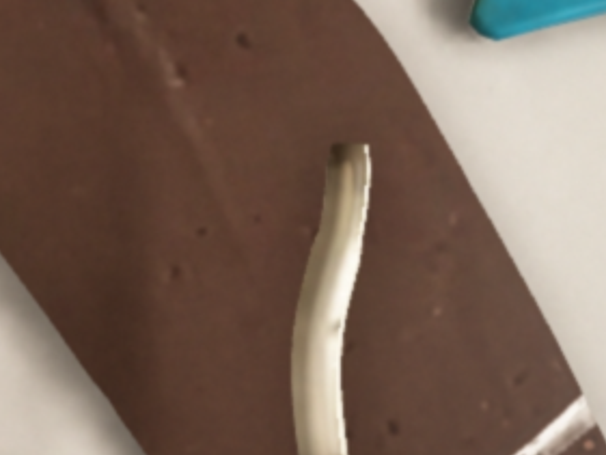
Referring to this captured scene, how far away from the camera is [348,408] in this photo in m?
0.118

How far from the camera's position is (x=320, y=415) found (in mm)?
85

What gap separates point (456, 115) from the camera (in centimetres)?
12.6

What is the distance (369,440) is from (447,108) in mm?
89

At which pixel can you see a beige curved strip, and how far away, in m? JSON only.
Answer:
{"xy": [320, 356], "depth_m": 0.084}

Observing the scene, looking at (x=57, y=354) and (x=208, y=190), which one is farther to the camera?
(x=57, y=354)

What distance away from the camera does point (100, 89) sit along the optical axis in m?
0.118

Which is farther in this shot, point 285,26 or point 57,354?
point 57,354

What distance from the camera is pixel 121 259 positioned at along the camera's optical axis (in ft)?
0.394

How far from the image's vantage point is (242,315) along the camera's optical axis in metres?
0.118

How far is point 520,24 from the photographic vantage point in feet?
0.377

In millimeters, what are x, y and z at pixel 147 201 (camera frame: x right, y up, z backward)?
(-38, 7, -119)

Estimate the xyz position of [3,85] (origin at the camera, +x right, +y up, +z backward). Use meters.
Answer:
(-0.073, 0.035, -0.120)

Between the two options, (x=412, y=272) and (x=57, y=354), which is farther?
(x=57, y=354)

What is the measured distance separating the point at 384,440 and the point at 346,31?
0.332 ft

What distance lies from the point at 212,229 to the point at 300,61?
46 mm

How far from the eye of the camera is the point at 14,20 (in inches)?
4.68

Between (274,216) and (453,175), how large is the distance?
45mm
